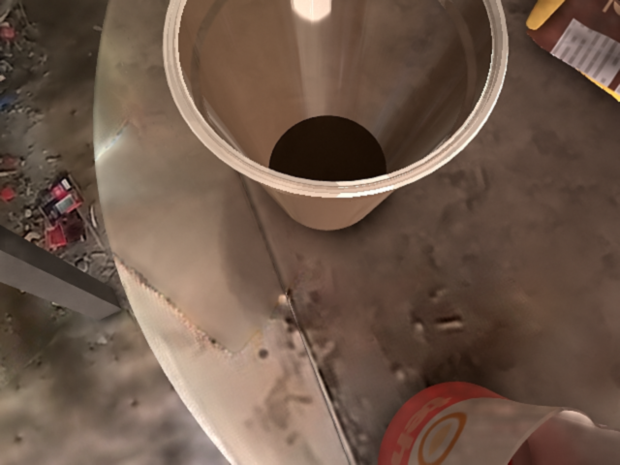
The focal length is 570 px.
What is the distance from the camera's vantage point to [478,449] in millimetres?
114

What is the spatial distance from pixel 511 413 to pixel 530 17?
0.155 metres

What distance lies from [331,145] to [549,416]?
122mm

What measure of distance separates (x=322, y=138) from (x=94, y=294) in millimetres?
1073

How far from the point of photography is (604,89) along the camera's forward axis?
0.686ft

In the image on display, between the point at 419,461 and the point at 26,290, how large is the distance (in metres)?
0.991

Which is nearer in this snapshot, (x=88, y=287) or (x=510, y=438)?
(x=510, y=438)

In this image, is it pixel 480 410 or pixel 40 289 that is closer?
pixel 480 410

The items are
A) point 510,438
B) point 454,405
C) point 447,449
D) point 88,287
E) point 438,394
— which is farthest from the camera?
point 88,287

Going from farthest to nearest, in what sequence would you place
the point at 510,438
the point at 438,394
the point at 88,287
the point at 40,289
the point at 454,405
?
the point at 88,287, the point at 40,289, the point at 438,394, the point at 454,405, the point at 510,438

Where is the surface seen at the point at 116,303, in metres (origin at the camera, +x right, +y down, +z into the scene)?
(-0.442, 0.163, 1.297)

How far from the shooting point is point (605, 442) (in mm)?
123

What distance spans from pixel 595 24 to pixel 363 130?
0.099 meters

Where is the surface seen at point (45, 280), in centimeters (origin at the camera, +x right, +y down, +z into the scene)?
(-46.0, 8.3, 98.4)

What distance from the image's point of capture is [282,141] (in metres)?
0.200

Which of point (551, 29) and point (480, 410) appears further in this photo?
point (551, 29)

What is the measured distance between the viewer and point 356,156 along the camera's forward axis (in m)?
0.199

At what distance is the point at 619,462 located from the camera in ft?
0.398

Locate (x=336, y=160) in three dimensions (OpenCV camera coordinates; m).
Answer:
(0.009, -0.025, 0.199)

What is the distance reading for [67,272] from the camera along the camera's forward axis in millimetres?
1066

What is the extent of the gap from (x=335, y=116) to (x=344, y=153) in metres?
0.014

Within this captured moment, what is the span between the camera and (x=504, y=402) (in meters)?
0.132

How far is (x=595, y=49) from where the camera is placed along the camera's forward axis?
0.692 ft
